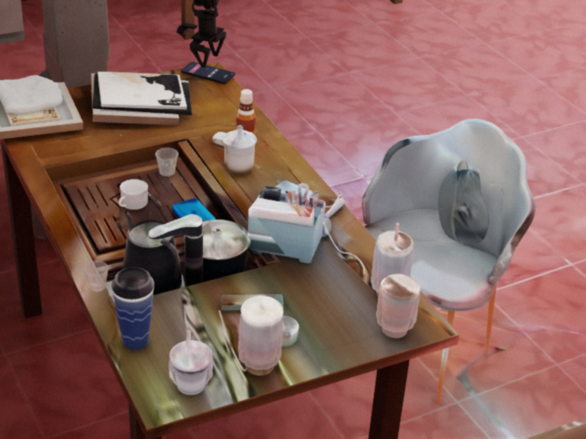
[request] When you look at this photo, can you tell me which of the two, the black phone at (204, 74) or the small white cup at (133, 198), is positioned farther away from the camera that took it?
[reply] the black phone
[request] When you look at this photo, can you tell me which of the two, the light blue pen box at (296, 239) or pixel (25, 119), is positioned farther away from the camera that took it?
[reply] pixel (25, 119)
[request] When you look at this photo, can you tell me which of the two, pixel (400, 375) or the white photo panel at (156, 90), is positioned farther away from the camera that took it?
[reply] the white photo panel at (156, 90)
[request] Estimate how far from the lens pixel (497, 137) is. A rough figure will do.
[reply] about 3.4 m
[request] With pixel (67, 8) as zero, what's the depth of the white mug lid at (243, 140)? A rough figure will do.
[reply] about -0.5 m
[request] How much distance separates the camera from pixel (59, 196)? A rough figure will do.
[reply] about 3.1 m
